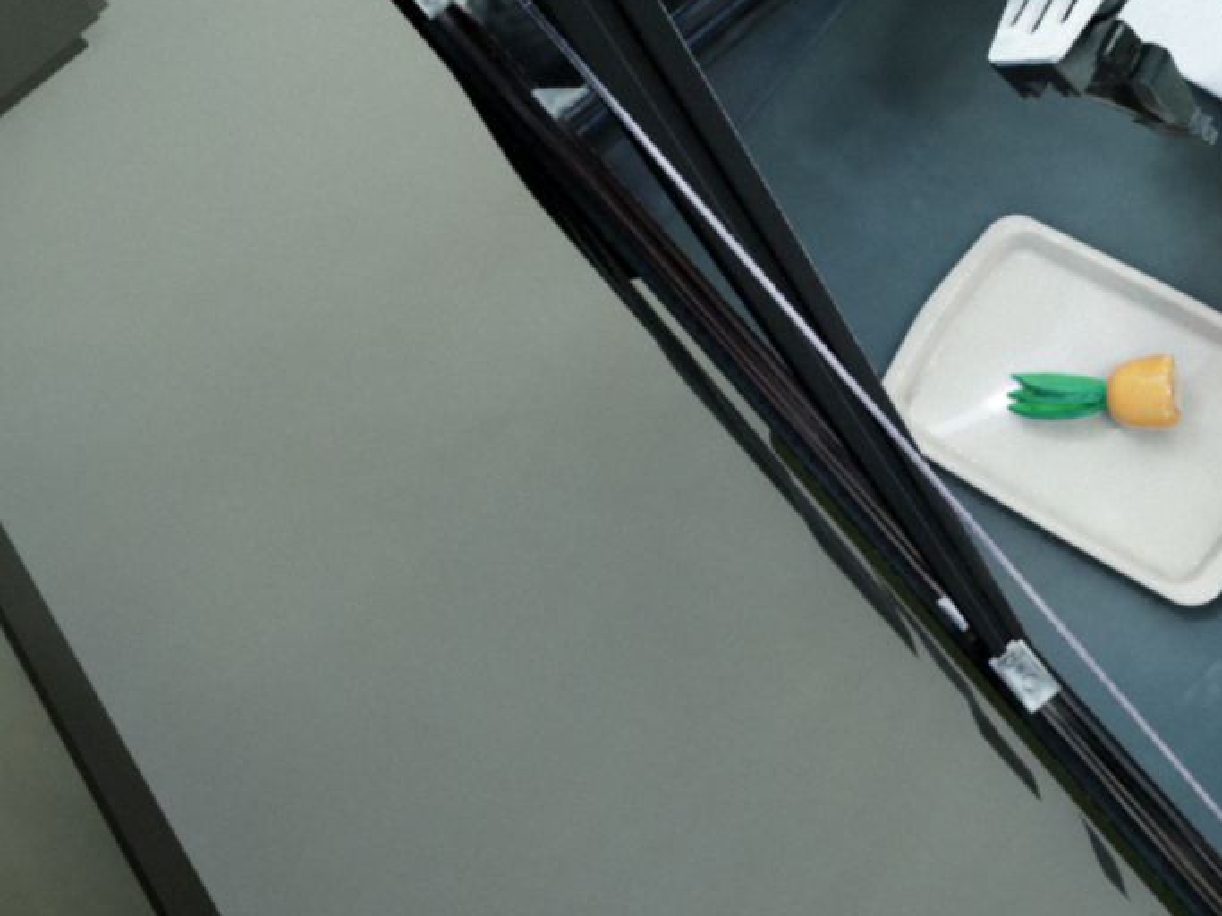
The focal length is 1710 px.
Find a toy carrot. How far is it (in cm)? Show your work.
Location: (1135, 385)
Endpoints: (1012, 391), (1180, 391)
Span in the image = 1180 − 1012 = 168 px
Actual span ≈ 9.5 cm
Depth = focal length × actual span / span in the image = 1710 × 9.5 / 168 = 96.7 cm
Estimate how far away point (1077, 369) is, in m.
0.946
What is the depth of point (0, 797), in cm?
157.6
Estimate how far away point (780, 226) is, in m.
0.438
